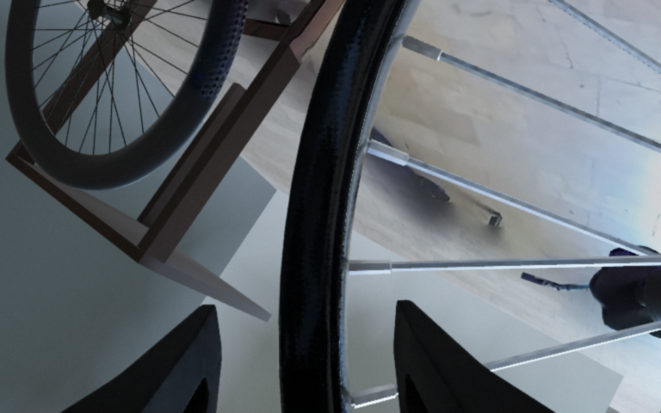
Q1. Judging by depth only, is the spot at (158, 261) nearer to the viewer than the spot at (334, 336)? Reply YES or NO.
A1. NO

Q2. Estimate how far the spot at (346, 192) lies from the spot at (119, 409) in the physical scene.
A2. 7.2 centimetres

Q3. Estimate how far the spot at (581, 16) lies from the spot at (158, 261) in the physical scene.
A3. 131.9 centimetres

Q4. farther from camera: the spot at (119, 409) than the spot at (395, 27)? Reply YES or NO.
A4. NO

